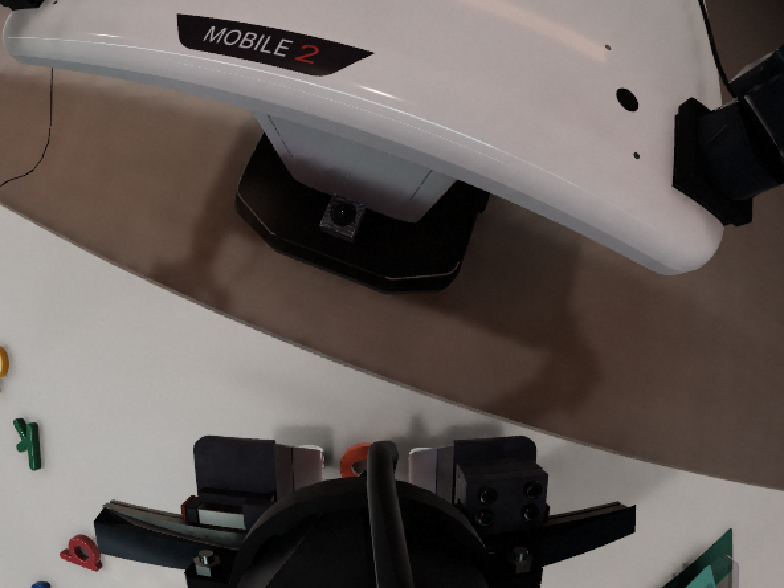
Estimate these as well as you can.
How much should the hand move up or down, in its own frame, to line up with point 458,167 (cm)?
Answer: up 16.0
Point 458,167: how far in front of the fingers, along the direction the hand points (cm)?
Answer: 2.7
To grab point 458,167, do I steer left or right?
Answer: right
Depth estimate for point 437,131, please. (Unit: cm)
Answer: 21.4
